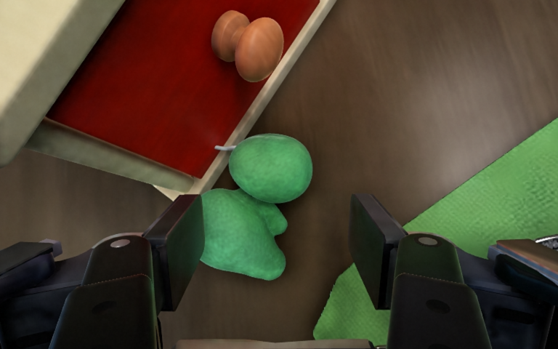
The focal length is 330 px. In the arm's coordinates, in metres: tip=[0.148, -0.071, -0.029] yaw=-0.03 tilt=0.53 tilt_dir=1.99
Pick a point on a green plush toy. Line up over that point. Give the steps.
Green plush toy: at (267, 165)
Spot straight below the gripper: (297, 223)
Gap right in the image ≈ -0.006 m
Gap up in the image ≈ 0.022 m
Image right, in the arm's axes = (cos(yaw), sin(yaw)) = (cos(-0.03), sin(-0.03)) = (1.000, -0.030)
Image up, in the arm's axes = (-sin(yaw), cos(yaw)) = (0.030, 1.000)
Move = gap right * image right + gap up * image up = -0.006 * (1.000, -0.030) + 0.022 * (0.030, 1.000) = (-0.005, 0.022) m
Target = tip + move = (0.148, -0.071) + (-0.005, 0.022) = (0.143, -0.049) m
Length of the move = sqrt((-0.005)^2 + 0.022^2) = 0.023 m
Lined up before moving (within 0.02 m)? 0.023 >= 0.02, so no
